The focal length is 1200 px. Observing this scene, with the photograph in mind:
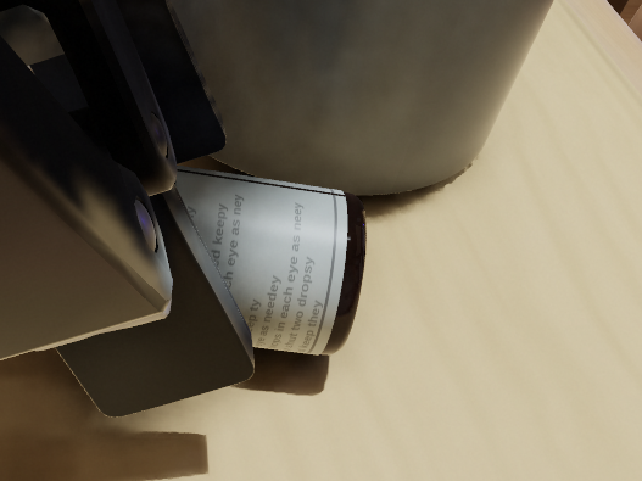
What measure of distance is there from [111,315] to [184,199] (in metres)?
0.07

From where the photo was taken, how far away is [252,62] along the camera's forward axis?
20.4 centimetres

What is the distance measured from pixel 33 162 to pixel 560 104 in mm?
198

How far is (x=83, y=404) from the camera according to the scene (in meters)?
0.17

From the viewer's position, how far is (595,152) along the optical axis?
0.830 ft

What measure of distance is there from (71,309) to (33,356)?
0.259 feet

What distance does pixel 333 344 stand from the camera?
7.05 inches

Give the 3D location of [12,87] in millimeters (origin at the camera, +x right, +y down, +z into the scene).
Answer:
(-21, -11, 84)

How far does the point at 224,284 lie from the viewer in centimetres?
15.4

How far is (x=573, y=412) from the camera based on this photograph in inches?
7.61

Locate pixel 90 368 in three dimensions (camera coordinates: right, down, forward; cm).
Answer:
(-2.9, 1.6, 15.3)

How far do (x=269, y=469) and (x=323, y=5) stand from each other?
0.243 ft

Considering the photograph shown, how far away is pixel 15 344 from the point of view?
0.11 metres

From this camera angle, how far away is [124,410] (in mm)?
161

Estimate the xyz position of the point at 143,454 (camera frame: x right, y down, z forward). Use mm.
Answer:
(-25, 30, 169)

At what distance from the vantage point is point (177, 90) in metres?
0.18

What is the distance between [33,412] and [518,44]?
10.6 cm
